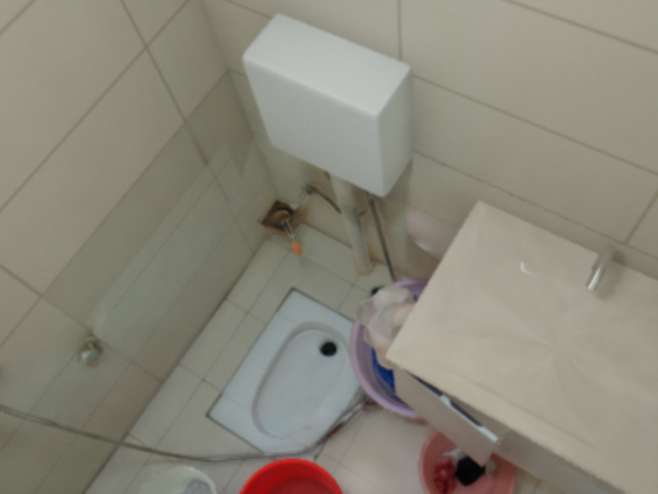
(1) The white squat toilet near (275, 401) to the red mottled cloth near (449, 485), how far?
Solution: 0.74m.
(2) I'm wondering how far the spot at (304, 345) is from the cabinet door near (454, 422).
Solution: 1.00m.
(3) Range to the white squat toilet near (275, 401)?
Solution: 2.55m.
